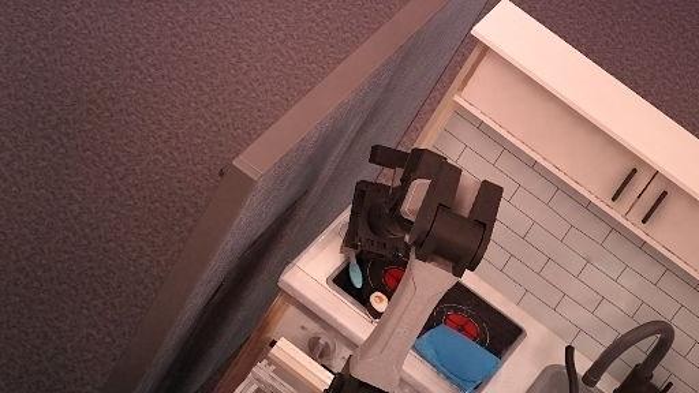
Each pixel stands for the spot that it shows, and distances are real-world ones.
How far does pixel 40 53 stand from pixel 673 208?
1.640 metres

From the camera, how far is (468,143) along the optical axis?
12.074 feet

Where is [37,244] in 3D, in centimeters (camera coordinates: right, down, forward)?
(-55.0, 8.5, 436.1)

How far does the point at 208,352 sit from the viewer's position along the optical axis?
160.81 inches

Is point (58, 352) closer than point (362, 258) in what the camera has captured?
No

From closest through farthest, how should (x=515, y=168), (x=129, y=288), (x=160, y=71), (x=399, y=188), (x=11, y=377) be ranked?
(x=399, y=188)
(x=515, y=168)
(x=11, y=377)
(x=129, y=288)
(x=160, y=71)

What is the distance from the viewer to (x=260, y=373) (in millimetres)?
3429

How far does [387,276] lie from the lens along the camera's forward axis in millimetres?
3686

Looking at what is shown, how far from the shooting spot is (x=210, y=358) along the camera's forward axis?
13.652 feet

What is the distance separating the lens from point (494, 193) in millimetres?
3225

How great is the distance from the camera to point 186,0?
503.5 centimetres

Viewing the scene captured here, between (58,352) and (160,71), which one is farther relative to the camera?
(160,71)

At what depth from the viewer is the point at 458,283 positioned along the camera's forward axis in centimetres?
374.6

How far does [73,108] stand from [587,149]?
1.429m

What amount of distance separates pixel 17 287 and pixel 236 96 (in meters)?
0.798

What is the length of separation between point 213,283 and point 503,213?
0.449m

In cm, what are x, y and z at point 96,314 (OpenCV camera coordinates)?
(-44.0, 20.5, 430.4)
